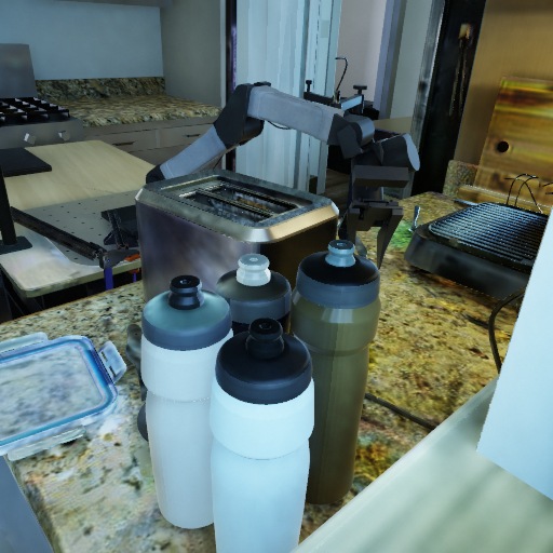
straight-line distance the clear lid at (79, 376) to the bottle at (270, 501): 0.368 m
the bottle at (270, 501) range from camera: 0.345 m
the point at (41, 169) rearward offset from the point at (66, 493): 1.216 m
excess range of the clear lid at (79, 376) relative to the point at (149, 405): 0.225 m
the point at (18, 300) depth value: 1.739 m
